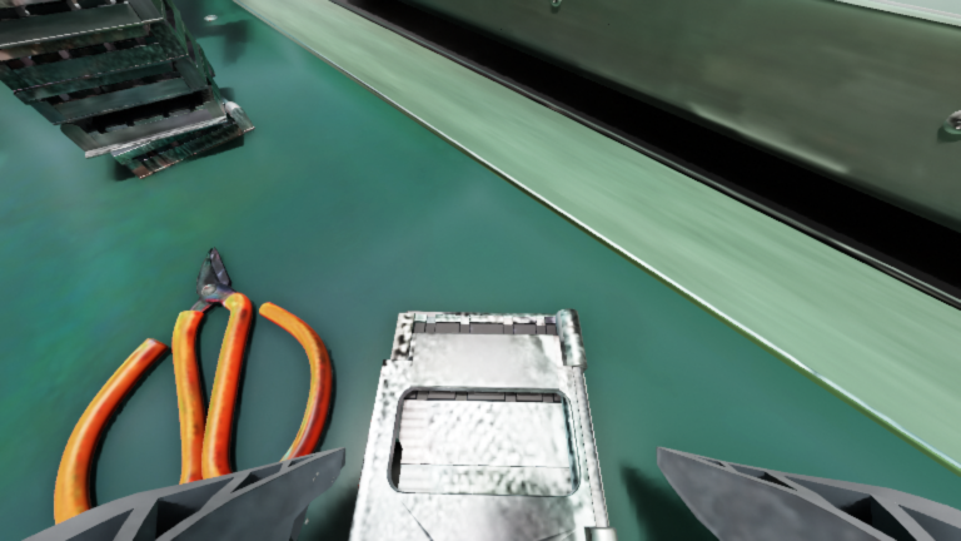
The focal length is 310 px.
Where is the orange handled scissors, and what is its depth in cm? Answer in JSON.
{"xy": [209, 451], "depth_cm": 10.6}
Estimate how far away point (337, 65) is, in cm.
29.0
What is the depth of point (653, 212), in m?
0.185
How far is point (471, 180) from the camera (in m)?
0.198
